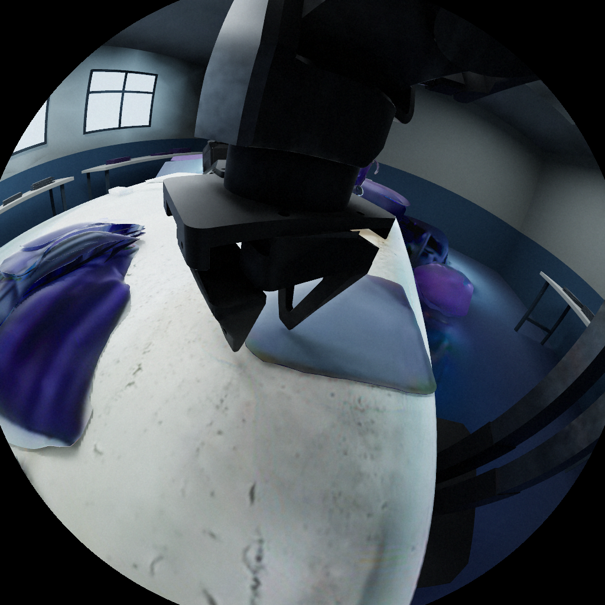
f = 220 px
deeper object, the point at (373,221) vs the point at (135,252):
The point at (135,252).
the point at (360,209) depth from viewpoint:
9.6 cm.
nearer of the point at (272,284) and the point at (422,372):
The point at (272,284).
